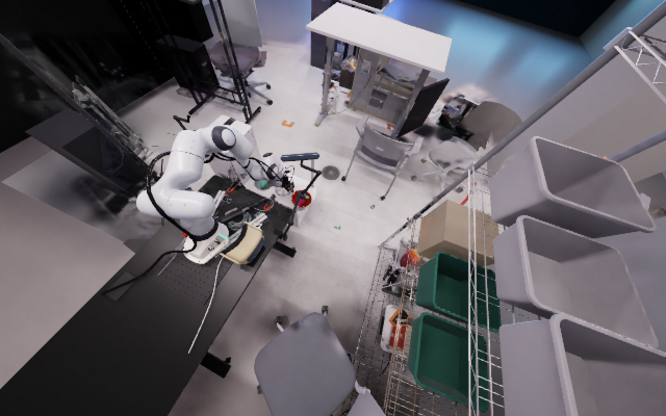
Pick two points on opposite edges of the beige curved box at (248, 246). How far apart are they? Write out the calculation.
True span ≈ 12.5 cm
Edge pixels: (237, 238), (257, 253)
Span in pixels = √((257 − 237)² + (253 − 238)²) = 25 px
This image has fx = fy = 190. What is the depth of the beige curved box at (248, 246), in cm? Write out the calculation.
Distance from the camera = focal length × true span ÷ span in pixels = 190 × 12.5 ÷ 25 = 95.0 cm
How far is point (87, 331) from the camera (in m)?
0.83
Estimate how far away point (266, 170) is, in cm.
118.7
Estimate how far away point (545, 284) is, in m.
0.62
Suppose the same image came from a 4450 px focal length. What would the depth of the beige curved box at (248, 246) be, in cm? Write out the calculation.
Distance from the camera = focal length × true span ÷ span in pixels = 4450 × 12.5 ÷ 25 = 2225.0 cm
